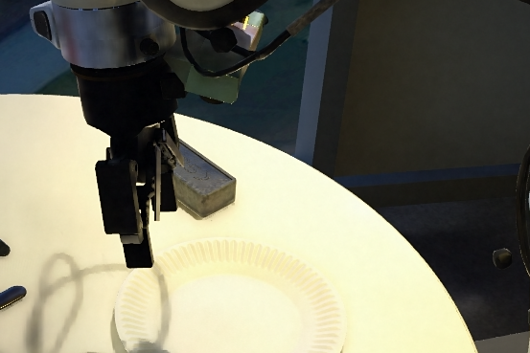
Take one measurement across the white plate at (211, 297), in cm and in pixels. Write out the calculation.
True size ≈ 22.3 cm
Opposite edges: (115, 321), (346, 321)
Size in pixels = 346 - 115 = 231 px
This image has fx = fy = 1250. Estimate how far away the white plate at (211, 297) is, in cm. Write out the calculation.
Distance = focal length × true size / size in pixels = 1250 × 22.3 / 231 = 120.7 cm
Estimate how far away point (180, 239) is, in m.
1.314
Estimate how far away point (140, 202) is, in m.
0.980
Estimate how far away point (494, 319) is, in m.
2.888
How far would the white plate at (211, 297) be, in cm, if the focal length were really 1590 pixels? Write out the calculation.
Distance = focal length × true size / size in pixels = 1590 × 22.3 / 231 = 153.5 cm
